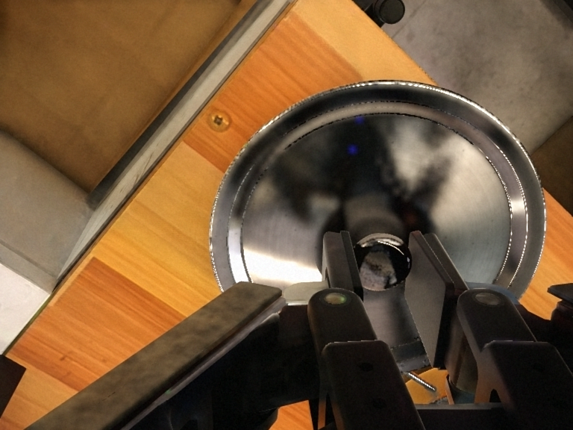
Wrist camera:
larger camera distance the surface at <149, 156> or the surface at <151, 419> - the surface at <149, 156>
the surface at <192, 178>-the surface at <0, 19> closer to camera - the surface at <192, 178>
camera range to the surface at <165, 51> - 28 cm
